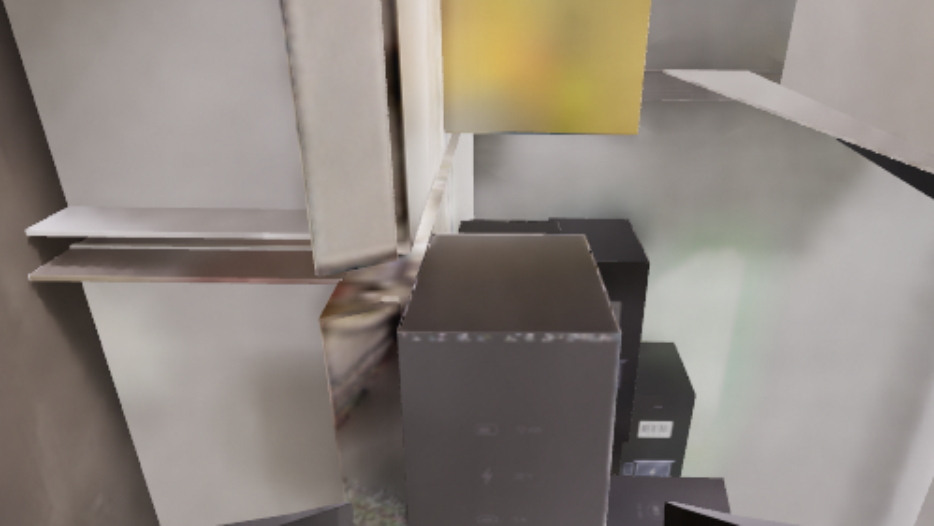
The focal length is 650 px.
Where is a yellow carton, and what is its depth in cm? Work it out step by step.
Pixel: (539, 10)
Opposite edges: (441, 41), (647, 41)
Size in pixels = 647 − 441 = 206 px
True size ≈ 10.7 cm
Depth = focal length × true size ÷ size in pixels = 650 × 10.7 ÷ 206 = 33.8 cm
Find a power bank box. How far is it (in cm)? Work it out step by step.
Pixel: (481, 334)
Opposite edges: (402, 424), (613, 424)
Size in pixels = 613 − 402 = 211 px
True size ≈ 7.0 cm
Depth = focal length × true size ÷ size in pixels = 650 × 7.0 ÷ 211 = 21.6 cm
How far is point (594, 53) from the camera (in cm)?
33.9
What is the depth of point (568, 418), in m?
0.214
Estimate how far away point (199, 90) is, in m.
0.251
